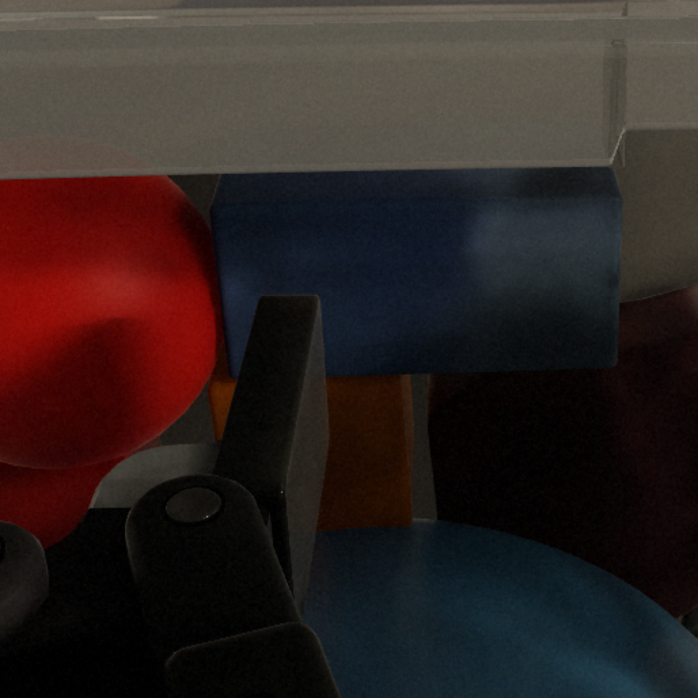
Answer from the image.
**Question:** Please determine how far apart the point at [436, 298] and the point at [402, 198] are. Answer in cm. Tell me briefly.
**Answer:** The point at [402, 198] lies at a distance from the point at [436, 298] of about 1.6 cm.

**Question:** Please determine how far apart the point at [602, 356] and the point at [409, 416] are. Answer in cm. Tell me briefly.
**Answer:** The point at [409, 416] lies at a distance from the point at [602, 356] of about 3.9 cm.

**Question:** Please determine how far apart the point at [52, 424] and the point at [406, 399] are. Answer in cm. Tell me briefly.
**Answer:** The point at [406, 399] lies at a distance from the point at [52, 424] of about 5.6 cm.

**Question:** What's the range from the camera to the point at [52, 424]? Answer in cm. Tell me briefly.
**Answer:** From where the picture was taken, the point at [52, 424] is about 20.3 cm away.

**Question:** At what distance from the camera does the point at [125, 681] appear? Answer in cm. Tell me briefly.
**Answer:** The camera is separated from the point at [125, 681] by 13.3 cm.

